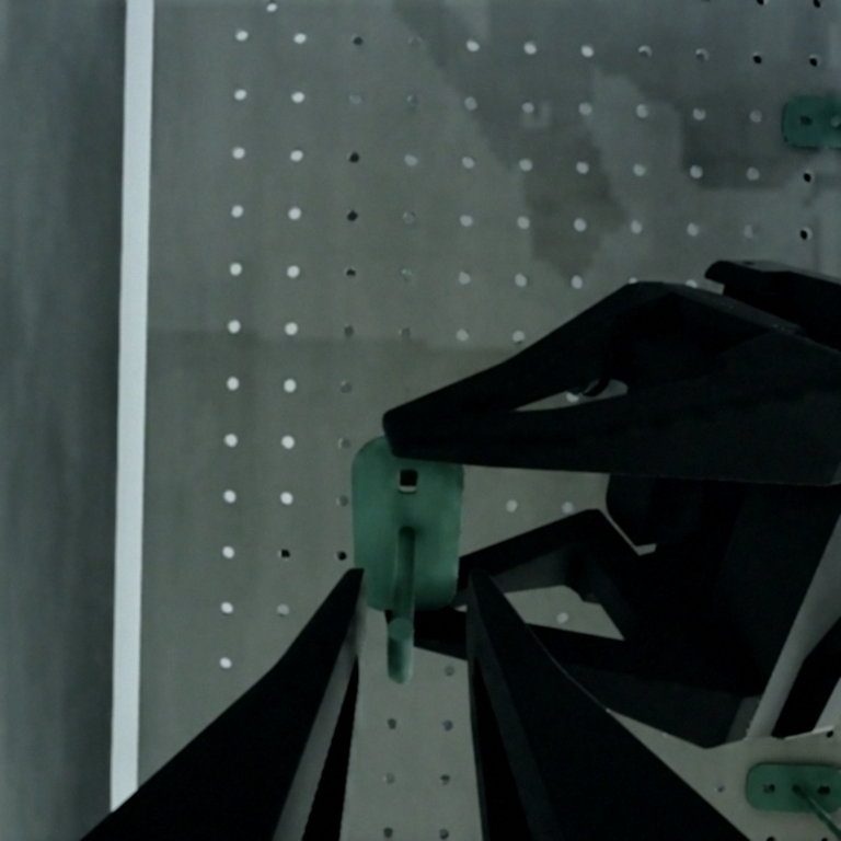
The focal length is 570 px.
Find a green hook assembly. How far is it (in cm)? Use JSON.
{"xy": [415, 529], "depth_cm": 12.1}
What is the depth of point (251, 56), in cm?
25.5
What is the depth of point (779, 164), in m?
0.260
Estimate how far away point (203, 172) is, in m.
0.256
